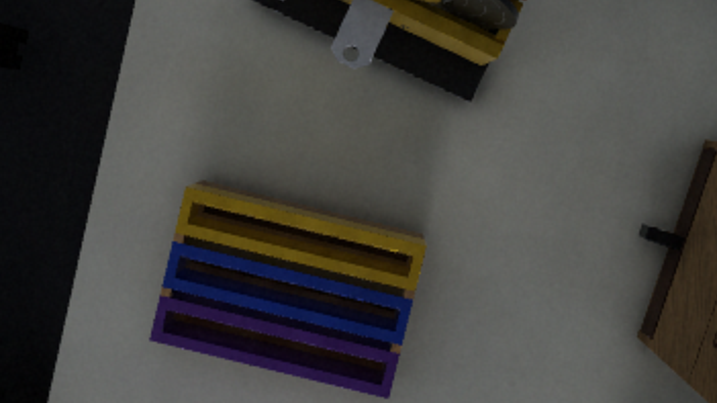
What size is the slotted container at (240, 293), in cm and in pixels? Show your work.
Real span: about 16.7 cm
Edge pixels: (169, 258), (408, 317)
Span in pixels = sqrt((408 - 169)^2 + (317 - 258)^2) = 246 px
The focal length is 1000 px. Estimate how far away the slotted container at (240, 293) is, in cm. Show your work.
Depth = focal length * real span / span in pixels = 1000 * 16.7 / 246 = 67.9 cm
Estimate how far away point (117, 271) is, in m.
0.741
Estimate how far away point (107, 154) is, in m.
0.737
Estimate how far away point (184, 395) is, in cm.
74.4
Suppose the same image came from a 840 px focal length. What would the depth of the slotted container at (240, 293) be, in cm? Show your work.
Depth = focal length * real span / span in pixels = 840 * 16.7 / 246 = 57.0 cm
